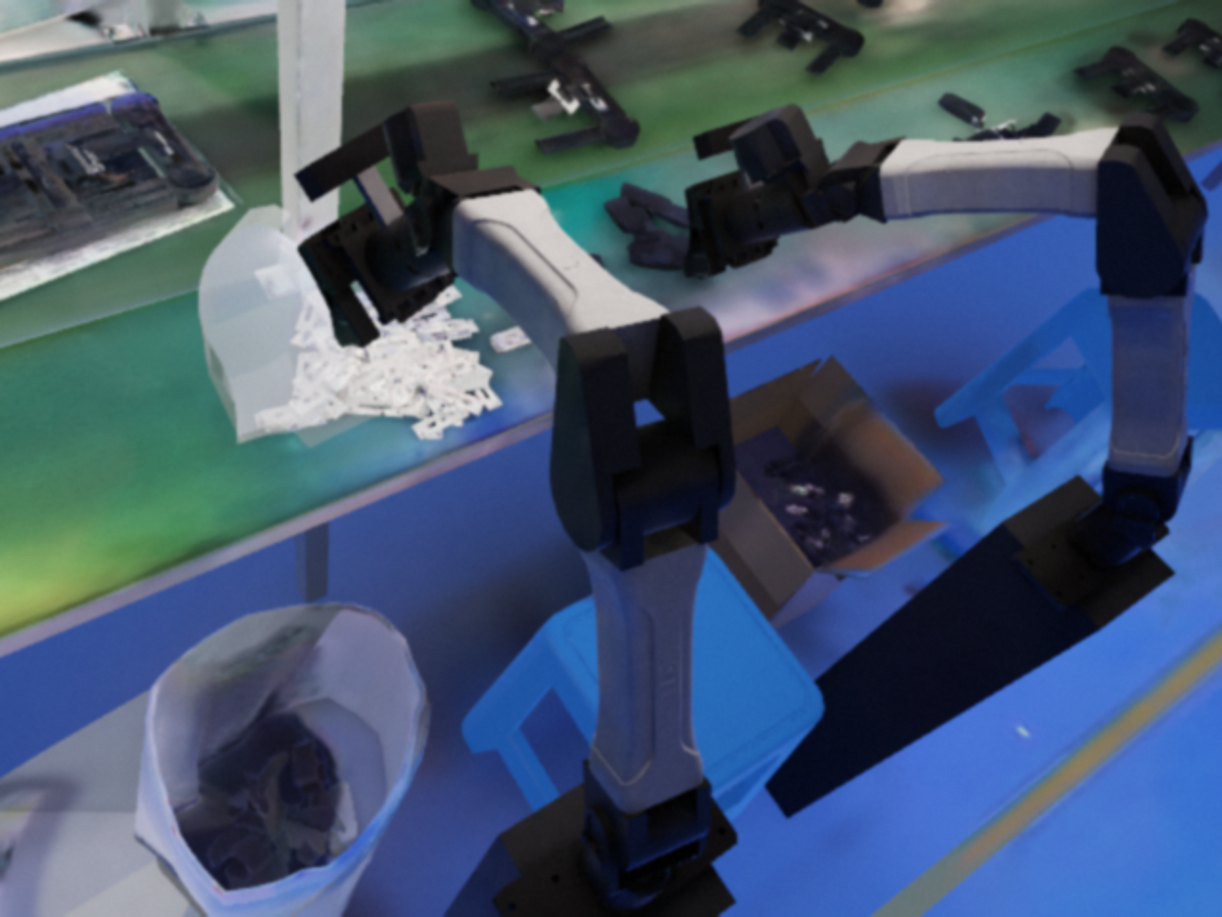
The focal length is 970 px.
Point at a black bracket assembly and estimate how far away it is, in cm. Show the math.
Position in the image: (1182, 111)
Opposite edges: (1099, 61), (1194, 114)
Size in pixels = sqrt((1194 - 1099)^2 + (114 - 61)^2) = 109 px
Real size ≈ 17.0 cm
Distance = focal length * real size / size in pixels = 970 * 17.0 / 109 = 151.3 cm
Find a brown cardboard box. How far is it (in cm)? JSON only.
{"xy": [816, 421], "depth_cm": 171.3}
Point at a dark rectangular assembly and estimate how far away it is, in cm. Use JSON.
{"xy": [27, 205], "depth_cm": 100.2}
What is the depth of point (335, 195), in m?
0.953
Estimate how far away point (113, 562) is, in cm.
83.1
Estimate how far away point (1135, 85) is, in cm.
156.6
